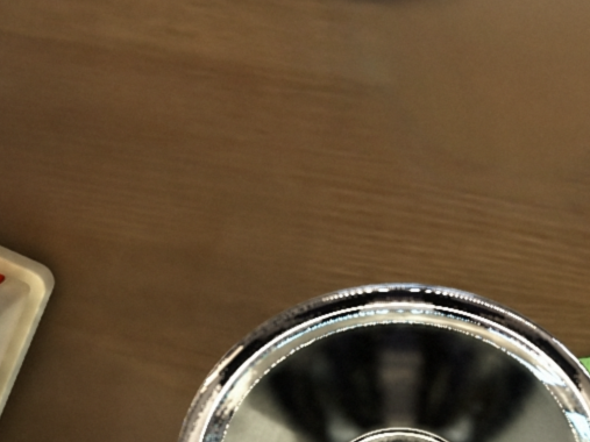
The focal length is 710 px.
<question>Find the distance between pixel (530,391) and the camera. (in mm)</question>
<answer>Estimated at 148 millimeters.</answer>
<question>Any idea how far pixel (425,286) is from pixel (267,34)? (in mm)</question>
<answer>Best guess: 147 millimeters.</answer>
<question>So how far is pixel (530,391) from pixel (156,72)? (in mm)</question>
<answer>The distance is about 182 millimeters.</answer>
